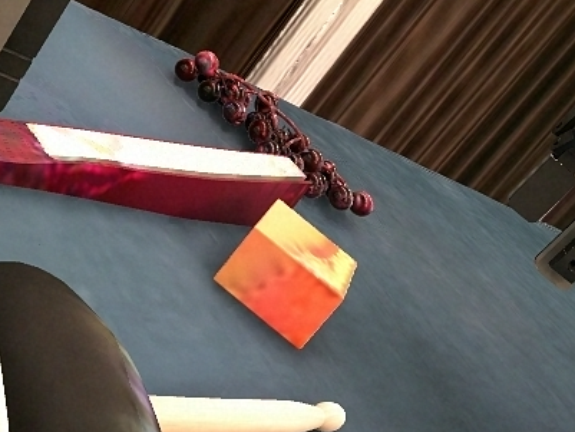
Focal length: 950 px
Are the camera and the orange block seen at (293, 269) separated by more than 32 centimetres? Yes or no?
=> yes
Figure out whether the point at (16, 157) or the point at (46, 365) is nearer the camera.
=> point at (46, 365)
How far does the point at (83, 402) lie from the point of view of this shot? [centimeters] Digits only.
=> 14.2
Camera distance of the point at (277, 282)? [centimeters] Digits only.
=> 47.1
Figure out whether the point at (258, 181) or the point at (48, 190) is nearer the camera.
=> point at (48, 190)
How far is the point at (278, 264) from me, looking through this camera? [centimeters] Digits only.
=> 46.9
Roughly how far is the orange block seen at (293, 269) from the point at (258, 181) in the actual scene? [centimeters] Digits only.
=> 8.4
